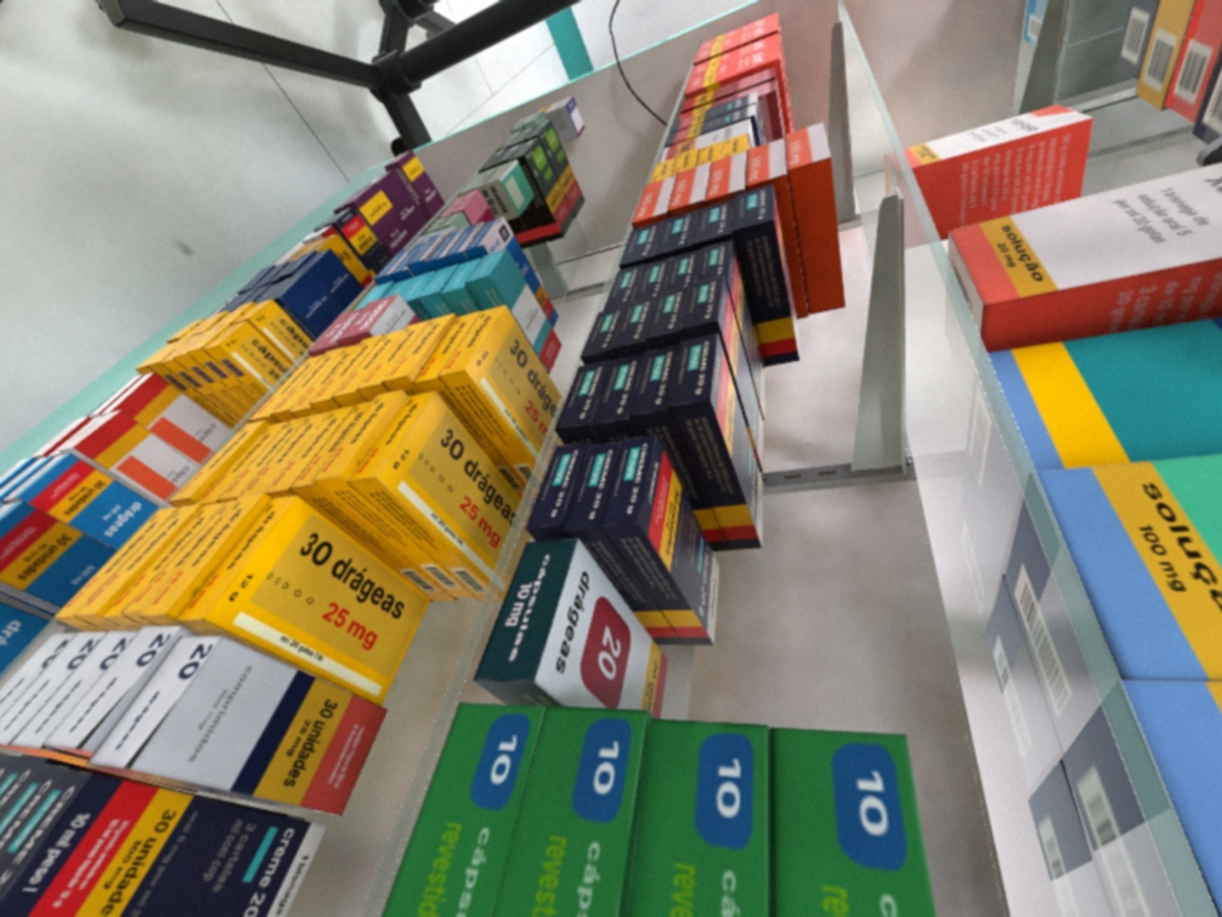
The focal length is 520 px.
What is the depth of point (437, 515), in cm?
33.9
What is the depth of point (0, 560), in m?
0.410
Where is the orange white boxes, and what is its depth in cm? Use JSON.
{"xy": [731, 176], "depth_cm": 37.8}
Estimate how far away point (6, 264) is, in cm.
57.8
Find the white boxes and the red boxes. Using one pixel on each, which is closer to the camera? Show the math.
White boxes: pixel (146, 684), depth ~ 23.9 cm
Red boxes: pixel (706, 79), depth ~ 61.9 cm
Comparison: 23.9 < 61.9
Closer to the camera: white boxes
